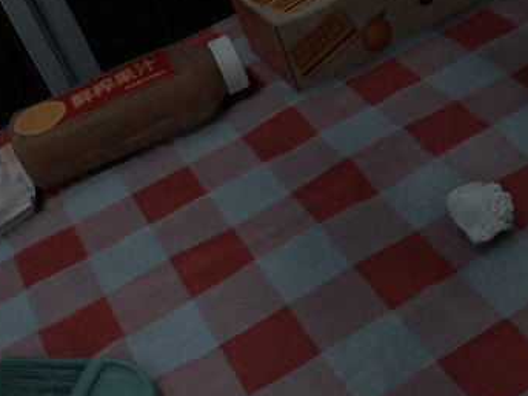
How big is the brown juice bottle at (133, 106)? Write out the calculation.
Actual span ≈ 14.4 cm
Endpoints: (17, 158), (219, 68)
Span in pixels = √((219 − 17)² + (158 − 68)²) = 221 px
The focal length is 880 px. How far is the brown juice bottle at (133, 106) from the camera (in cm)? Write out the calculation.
Distance from the camera = focal length × actual span ÷ span in pixels = 880 × 14.4 ÷ 221 = 57.3 cm
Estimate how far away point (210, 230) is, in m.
0.52
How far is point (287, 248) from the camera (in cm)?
49.0
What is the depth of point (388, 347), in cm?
42.2
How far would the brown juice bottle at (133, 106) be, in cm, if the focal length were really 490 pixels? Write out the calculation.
Distance from the camera = focal length × actual span ÷ span in pixels = 490 × 14.4 ÷ 221 = 31.9 cm
